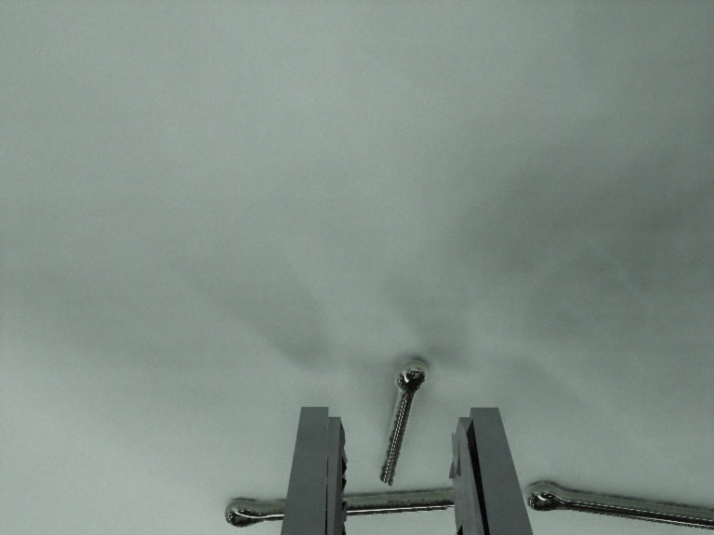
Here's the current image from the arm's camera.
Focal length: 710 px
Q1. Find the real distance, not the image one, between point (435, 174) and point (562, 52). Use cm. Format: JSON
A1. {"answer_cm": 2.4}

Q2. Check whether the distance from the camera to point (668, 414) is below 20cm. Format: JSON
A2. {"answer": true}

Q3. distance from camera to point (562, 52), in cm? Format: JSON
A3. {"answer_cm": 9.2}

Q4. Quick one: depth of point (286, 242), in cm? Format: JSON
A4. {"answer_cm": 11.3}

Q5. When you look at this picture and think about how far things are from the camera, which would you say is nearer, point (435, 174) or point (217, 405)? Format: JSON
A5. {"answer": "point (435, 174)"}

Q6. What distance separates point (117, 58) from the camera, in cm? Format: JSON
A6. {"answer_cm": 9.2}

